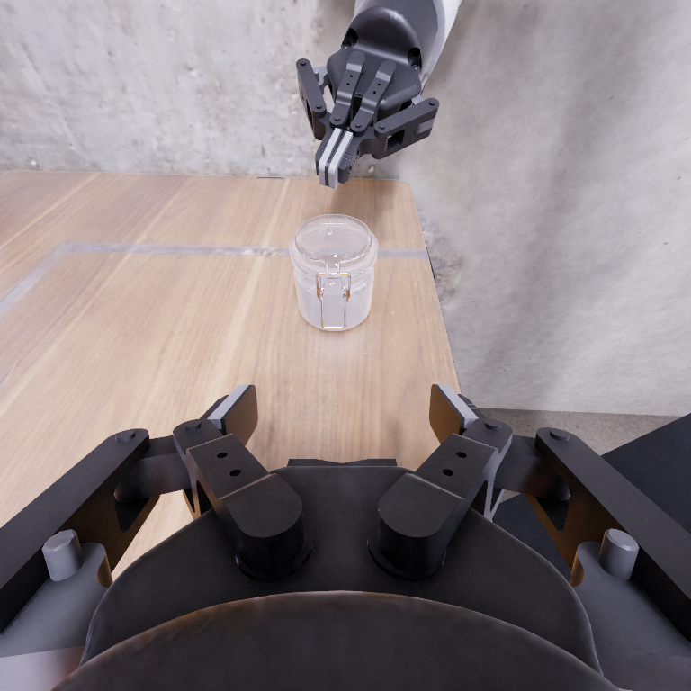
Taking depth into account, the spot at pixel 624,308 and the clear jar seen at 328,251 are 885 mm apart.
Comparing the clear jar seen at 328,251 and the spot at pixel 402,317, the more distant object is the spot at pixel 402,317.
From the look of it, the spot at pixel 118,354 is 287 mm from the camera.
Between the spot at pixel 392,38 and the spot at pixel 522,390, the greater distance from the camera belongs to the spot at pixel 522,390.
Along the camera's viewing axis, the spot at pixel 112,268 is 368 mm out.
Seen from the camera, the spot at pixel 658,327 lies at a depth of 802 mm.
The real-world distance between the spot at pixel 392,38 and the spot at pixel 522,390 is approximately 1125 mm.
In this image, the depth of the spot at pixel 624,308 is roughly 754 mm.
